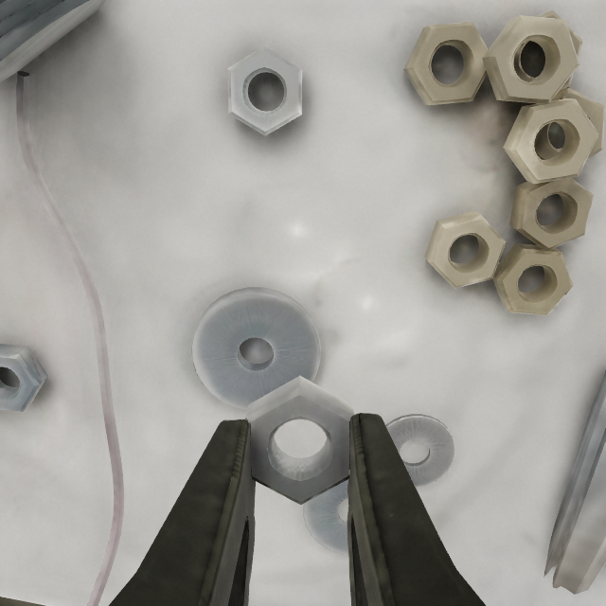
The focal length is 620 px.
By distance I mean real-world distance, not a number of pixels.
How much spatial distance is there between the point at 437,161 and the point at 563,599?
142 millimetres

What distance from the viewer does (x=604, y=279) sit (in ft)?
0.551

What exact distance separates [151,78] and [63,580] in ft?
0.521

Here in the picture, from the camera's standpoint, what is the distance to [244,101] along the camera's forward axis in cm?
14.6

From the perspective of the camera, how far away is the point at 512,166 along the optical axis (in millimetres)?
158

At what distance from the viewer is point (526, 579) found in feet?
0.646

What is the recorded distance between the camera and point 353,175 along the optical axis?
159mm

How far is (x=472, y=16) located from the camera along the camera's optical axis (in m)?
0.147

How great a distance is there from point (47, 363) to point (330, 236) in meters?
0.089

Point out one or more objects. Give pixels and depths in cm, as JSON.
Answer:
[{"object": "beige metal nut", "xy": [525, 127], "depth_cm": 14.0}, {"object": "steel nut", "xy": [279, 410], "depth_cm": 9.7}]

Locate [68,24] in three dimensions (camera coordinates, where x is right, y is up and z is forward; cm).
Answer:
(-5.2, 6.2, 13.6)

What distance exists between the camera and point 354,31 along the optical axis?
148 mm

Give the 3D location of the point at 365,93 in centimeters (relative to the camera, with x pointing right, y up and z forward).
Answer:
(1.5, 5.2, 15.3)

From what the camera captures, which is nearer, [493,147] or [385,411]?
[493,147]

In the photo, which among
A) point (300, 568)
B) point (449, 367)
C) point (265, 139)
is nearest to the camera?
point (265, 139)

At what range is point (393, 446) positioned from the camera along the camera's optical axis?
9.0cm

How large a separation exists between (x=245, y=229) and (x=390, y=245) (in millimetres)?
39

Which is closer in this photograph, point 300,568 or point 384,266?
point 384,266
